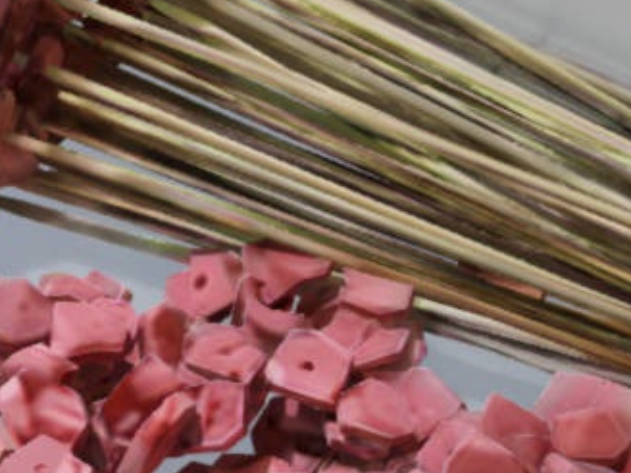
In camera coordinates, pixel x=466, y=108 has a depth of 1.018m.
The image puts pixel x=470, y=91 at a depth of 1.018m.
The image puts pixel x=143, y=460 at a depth of 0.952m.
Pixel x=247, y=114 appears at a camera distance of 1.008m.
The distance from the camera to pixel x=227, y=89 is 1.008m.
